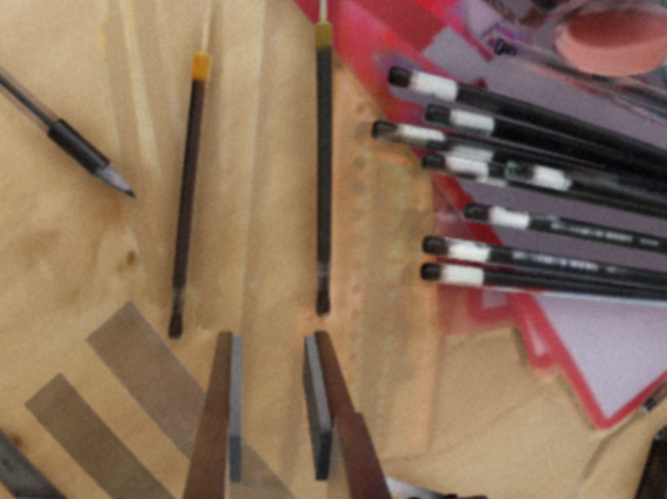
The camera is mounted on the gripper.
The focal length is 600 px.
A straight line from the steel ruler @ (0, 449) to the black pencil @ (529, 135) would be 259 mm long.
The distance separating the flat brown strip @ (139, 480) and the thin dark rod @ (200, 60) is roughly 181 mm.
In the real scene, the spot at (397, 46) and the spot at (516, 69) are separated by 46 mm, point to point.
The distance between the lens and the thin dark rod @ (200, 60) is 194 mm.
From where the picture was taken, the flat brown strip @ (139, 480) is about 246 mm away.
